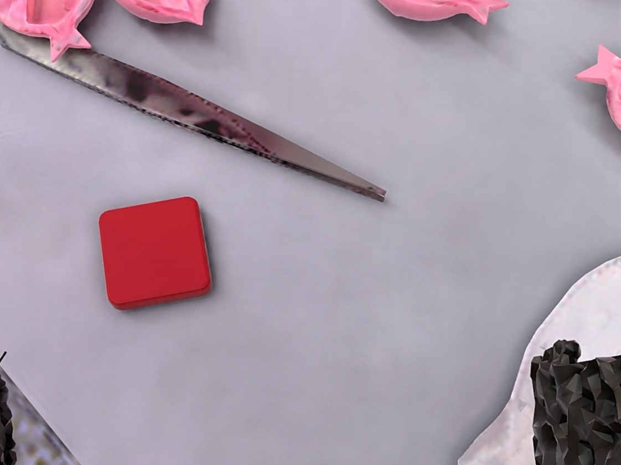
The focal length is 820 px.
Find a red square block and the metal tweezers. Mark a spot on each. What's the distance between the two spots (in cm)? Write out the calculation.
Red square block: at (164, 246), depth: about 20.2 cm
Metal tweezers: at (225, 127), depth: about 21.5 cm
Offset across the image: about 3.4 cm
Depth offset = 21.5 - 20.2 = 1.3 cm
Straight-line distance = sqrt(offset across the image^2 + depth offset^2) = sqrt(3.4^2 + 1.3^2) = 3.6 cm
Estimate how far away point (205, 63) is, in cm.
22.8
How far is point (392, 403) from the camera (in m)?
0.19
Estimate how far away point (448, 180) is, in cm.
21.3
